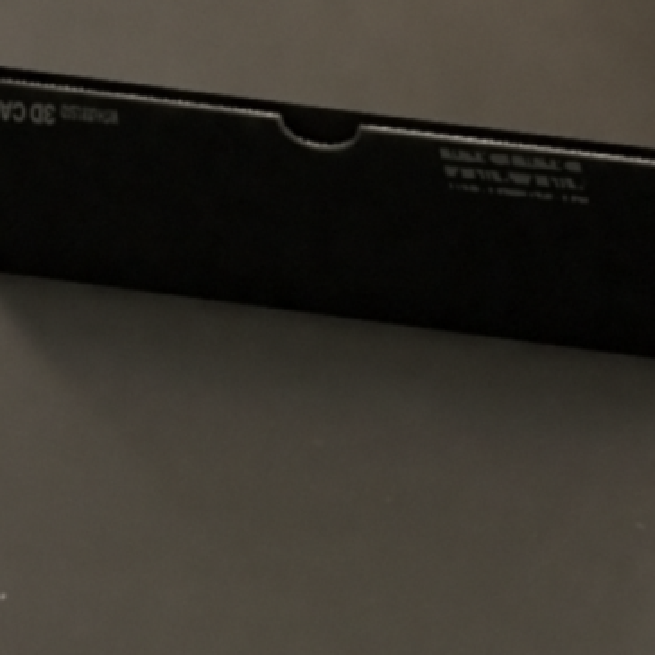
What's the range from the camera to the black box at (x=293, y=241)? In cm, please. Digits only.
78
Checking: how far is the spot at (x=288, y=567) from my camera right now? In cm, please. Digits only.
74
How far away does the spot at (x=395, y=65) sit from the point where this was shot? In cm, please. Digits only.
75
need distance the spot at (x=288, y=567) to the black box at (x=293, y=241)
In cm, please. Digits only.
9
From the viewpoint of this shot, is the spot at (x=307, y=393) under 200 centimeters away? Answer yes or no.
Yes
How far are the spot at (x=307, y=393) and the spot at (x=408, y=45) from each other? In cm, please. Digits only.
10
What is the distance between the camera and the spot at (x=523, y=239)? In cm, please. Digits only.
76
